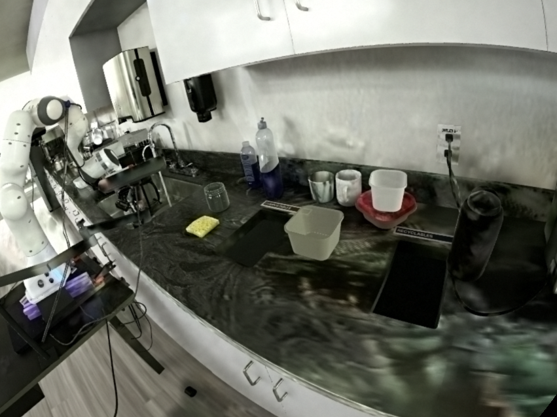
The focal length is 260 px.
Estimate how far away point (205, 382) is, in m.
1.026
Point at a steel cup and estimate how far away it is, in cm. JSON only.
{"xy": [323, 194], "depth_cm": 79.5}
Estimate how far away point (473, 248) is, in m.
0.353
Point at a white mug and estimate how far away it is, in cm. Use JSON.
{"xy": [348, 189], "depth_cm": 73.3}
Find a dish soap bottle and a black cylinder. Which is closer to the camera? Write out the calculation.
Dish soap bottle: at (270, 179), depth ≈ 86.0 cm
Black cylinder: at (471, 248), depth ≈ 35.6 cm
Comparison: 35.6 < 86.0
Closer to the camera: black cylinder
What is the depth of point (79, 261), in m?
0.912
